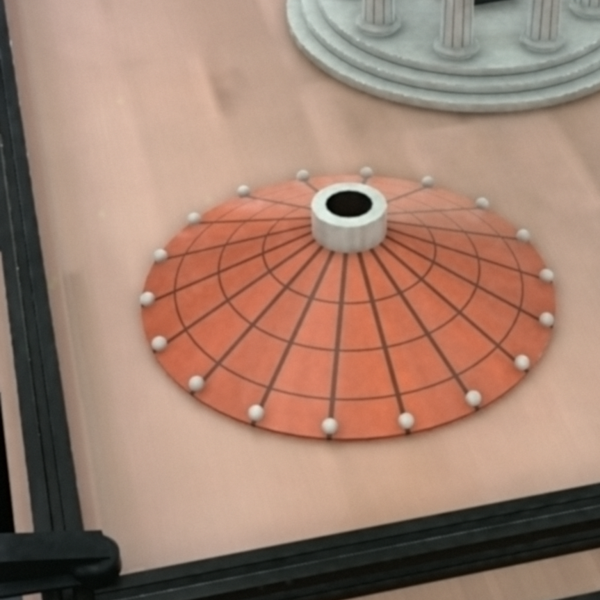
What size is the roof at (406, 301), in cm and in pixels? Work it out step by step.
Physical size ≈ 20.4 cm
Edges: (141, 314), (555, 295)
Size in the image = √((555 − 141)² + (314 − 295)²) = 414 px
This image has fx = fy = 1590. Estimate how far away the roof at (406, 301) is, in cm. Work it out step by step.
Depth = focal length × physical size ÷ size in the image = 1590 × 20.4 ÷ 414 = 78.3 cm
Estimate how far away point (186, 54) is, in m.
0.98
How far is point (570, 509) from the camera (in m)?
0.67
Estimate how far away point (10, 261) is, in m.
0.78
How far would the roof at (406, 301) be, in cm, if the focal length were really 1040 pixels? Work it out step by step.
Depth = focal length × physical size ÷ size in the image = 1040 × 20.4 ÷ 414 = 51.2 cm
